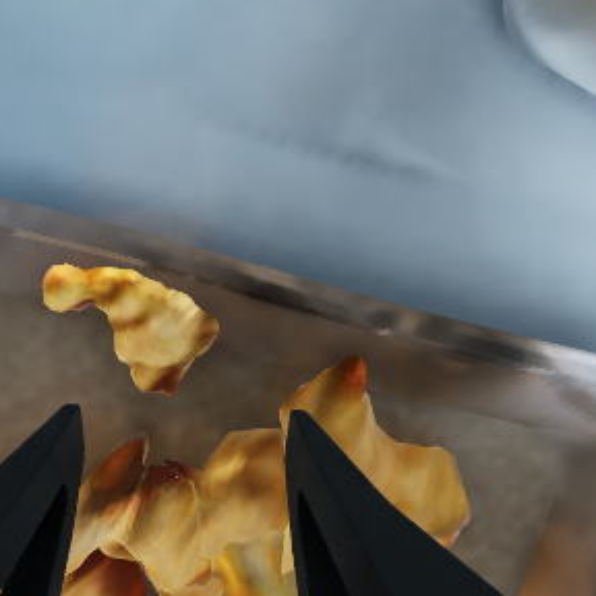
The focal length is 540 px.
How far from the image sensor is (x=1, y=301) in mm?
140

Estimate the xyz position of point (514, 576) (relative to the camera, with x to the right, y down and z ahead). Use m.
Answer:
(0.061, 0.084, 0.185)

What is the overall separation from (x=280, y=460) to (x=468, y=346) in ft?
0.189

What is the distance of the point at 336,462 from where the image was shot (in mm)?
89

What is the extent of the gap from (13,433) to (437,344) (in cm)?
12.1

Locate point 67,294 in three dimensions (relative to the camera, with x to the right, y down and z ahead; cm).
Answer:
(-6.2, -0.1, 13.1)

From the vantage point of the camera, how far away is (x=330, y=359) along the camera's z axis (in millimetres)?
152

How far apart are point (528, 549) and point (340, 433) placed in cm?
8.0

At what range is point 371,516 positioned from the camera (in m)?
0.075

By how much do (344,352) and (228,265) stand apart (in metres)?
0.041

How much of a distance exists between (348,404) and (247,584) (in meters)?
0.051

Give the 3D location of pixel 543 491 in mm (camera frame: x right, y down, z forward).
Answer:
(68, 57, 182)

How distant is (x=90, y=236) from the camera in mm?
124

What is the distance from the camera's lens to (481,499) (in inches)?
7.02

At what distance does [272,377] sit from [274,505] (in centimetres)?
3.4

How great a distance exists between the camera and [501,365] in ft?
0.488

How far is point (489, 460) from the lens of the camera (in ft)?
0.579

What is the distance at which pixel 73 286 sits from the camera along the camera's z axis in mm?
131
